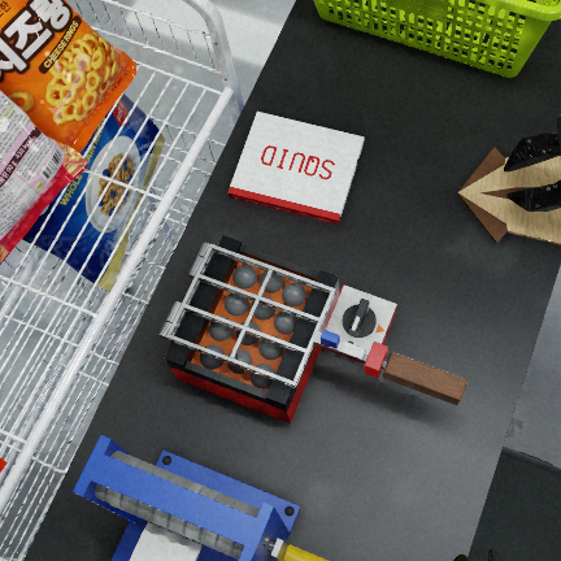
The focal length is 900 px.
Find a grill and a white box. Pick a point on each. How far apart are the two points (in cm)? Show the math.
Grill: at (414, 379), depth ≈ 90.4 cm
White box: at (277, 177), depth ≈ 109.8 cm
Gap in the image plane ≈ 27.1 cm
Depth gap = 109.8 - 90.4 = 19.4 cm
Distance = sqrt(gap in the image plane^2 + depth gap^2) = sqrt(27.1^2 + 19.4^2) = 33.3 cm
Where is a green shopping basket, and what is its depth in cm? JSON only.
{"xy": [533, 21], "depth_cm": 101.1}
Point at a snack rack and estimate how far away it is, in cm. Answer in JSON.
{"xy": [13, 481], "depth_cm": 97.7}
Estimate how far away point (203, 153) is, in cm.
214.8
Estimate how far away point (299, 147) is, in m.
1.11
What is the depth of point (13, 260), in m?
2.05
